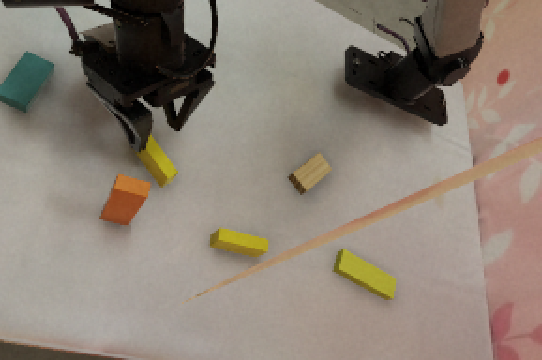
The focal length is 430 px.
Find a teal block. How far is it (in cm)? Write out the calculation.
Location: (12, 92)
Edges: (9, 105), (41, 57)
Apparent span = sqrt((41 - 9)^2 + (105 - 57)^2) = 58 px
Actual span: about 6.1 cm
Distance from the camera = focal length * actual span / apparent span = 430 * 6.1 / 58 = 45.2 cm
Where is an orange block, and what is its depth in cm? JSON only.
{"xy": [126, 203], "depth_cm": 38.3}
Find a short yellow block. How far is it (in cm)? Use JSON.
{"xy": [162, 175], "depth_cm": 45.3}
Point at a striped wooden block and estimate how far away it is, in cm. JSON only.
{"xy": [301, 177], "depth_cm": 55.1}
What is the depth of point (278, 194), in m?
0.54
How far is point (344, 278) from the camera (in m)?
0.54
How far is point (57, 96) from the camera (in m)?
0.45
